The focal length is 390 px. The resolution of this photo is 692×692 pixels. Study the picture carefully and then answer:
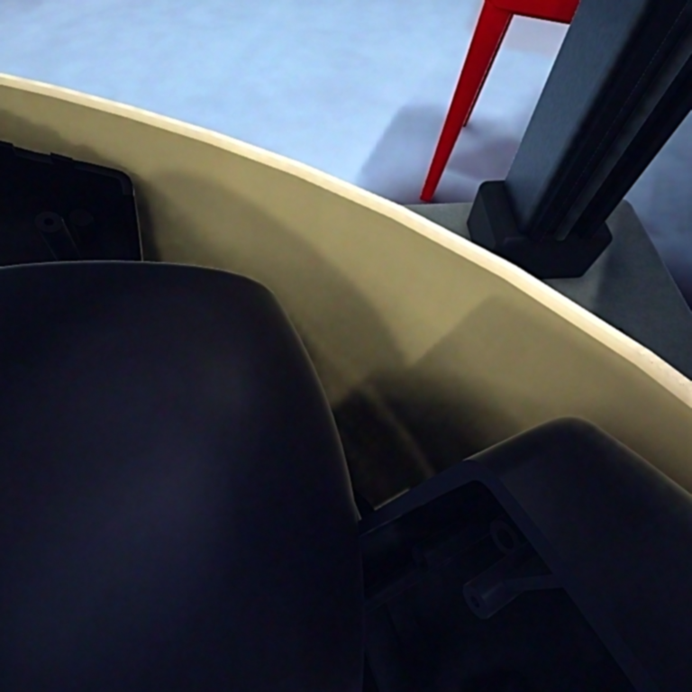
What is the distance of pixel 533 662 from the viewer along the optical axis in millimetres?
118

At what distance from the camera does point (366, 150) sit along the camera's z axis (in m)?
1.060

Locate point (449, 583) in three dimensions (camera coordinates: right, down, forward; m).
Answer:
(0.035, 0.080, 0.130)

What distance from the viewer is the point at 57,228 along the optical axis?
0.126 meters

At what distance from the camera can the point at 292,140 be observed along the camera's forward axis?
1.083m

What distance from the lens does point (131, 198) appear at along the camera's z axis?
0.136 m

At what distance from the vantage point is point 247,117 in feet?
3.723

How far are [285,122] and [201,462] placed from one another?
4.121 ft

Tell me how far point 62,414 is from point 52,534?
1.9cm

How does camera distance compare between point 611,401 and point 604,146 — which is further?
point 604,146

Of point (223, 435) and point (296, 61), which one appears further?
point (296, 61)

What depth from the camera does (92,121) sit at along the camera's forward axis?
0.126 metres

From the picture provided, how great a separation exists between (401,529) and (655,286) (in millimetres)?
651

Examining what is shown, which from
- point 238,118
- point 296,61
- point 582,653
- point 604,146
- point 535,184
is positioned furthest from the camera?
point 296,61

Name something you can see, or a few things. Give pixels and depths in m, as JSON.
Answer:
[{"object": "red stool", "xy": [496, 29], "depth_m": 0.656}]

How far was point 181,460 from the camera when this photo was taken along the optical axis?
0.071m

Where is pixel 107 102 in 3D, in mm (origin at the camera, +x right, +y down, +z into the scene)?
(-74, -75, 120)
